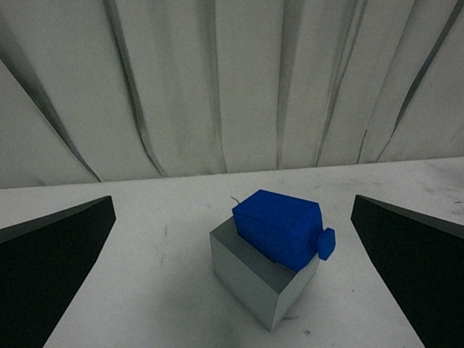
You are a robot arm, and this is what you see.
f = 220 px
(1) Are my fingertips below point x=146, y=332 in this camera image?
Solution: no
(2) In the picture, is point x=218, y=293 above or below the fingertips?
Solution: below
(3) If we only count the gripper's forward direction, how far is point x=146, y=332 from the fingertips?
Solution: 8.7 centimetres
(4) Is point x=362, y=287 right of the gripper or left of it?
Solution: right
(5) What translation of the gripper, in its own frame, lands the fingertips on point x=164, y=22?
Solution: left by 9.7 centimetres; up by 12.9 centimetres; forward by 30.2 centimetres
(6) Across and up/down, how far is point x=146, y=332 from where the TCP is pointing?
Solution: left by 9.0 centimetres; down by 19.7 centimetres
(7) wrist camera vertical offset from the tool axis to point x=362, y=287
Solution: down by 18.3 centimetres
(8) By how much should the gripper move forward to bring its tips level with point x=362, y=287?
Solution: 13.1 centimetres
